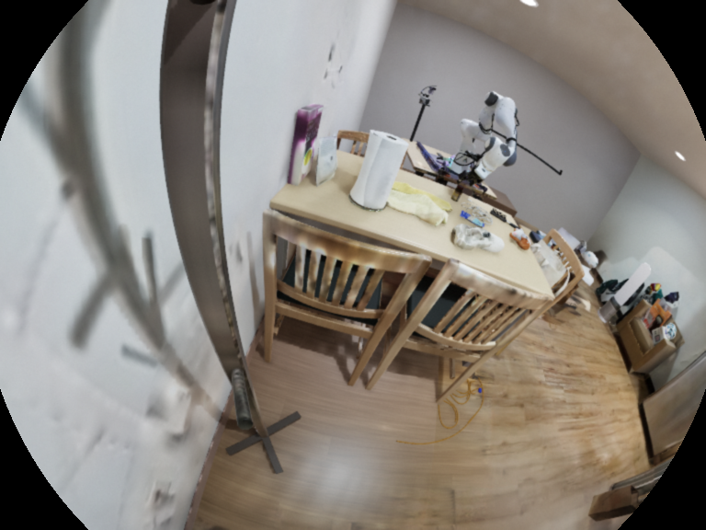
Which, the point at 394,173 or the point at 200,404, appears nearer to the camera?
the point at 200,404

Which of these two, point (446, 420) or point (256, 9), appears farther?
point (446, 420)

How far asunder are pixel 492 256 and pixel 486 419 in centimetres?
100.1

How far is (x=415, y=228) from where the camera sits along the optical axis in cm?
98.7

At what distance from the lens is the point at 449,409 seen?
4.025 feet

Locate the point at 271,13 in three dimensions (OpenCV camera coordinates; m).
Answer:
(-0.181, -0.560, 0.357)

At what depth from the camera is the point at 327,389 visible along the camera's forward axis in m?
1.19

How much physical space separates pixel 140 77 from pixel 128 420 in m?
0.57

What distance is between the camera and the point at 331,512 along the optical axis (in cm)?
74.1

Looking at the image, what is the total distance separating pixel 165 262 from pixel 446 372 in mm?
1520

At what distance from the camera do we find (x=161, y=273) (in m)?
0.38

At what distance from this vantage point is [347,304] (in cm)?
87.5

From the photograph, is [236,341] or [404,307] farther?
[404,307]

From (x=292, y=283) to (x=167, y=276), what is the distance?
63.0 cm

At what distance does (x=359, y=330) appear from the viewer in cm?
99.6

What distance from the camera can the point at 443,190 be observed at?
4.575 ft

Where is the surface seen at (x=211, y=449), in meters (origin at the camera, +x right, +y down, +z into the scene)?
(-0.578, 0.755, 0.754)
